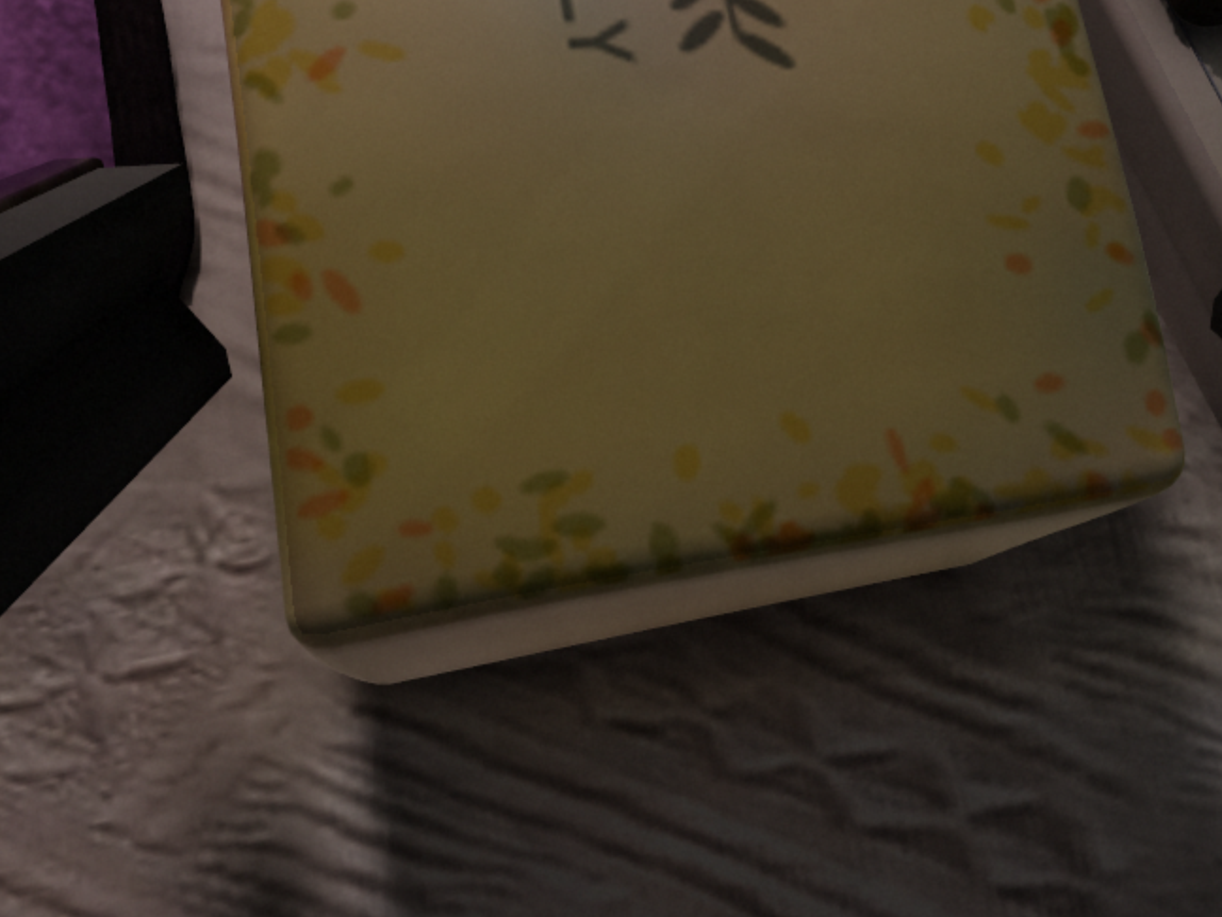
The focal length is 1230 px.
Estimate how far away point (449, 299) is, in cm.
11.0
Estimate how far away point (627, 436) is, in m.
0.109
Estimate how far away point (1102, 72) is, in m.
0.167
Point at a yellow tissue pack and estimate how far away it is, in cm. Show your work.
Pixel: (732, 348)
Edge pixels: (245, 223), (1112, 129)
Size in pixels = √((1112 - 245)² + (223 - 129)²) = 872 px
Real size ≈ 8.4 cm
Depth = focal length · real size / size in pixels = 1230 · 8.4 / 872 = 11.8 cm
